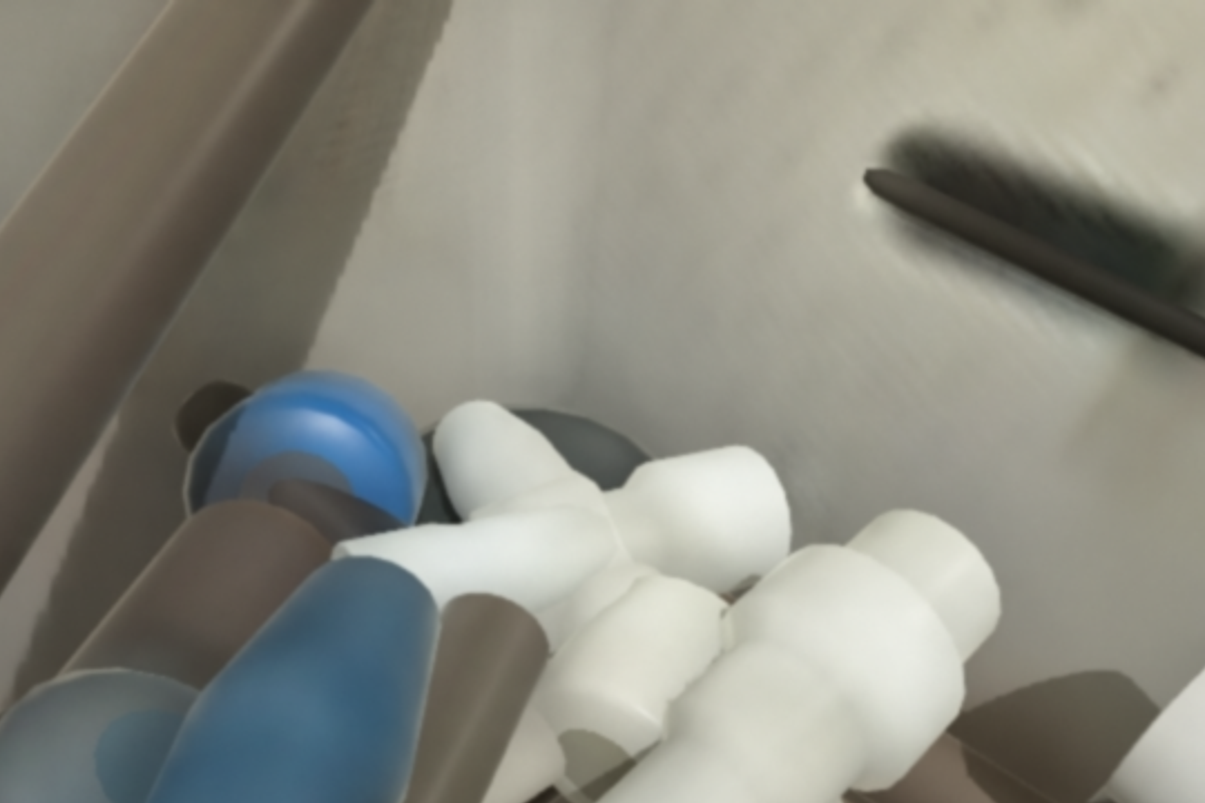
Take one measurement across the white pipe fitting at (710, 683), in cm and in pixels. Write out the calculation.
Real size ≈ 8.6 cm
Opposite edges: (395, 530), (901, 777)
Size in the image = √((901 - 395)² + (777 - 530)²) = 563 px
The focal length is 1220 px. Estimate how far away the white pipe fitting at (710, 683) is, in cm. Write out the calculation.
Depth = focal length × real size / size in the image = 1220 × 8.6 / 563 = 18.6 cm
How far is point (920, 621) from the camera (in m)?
0.18
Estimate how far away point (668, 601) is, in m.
0.19
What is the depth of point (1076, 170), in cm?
19.6
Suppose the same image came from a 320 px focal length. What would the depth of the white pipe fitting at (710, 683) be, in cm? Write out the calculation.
Depth = focal length × real size / size in the image = 320 × 8.6 / 563 = 4.9 cm
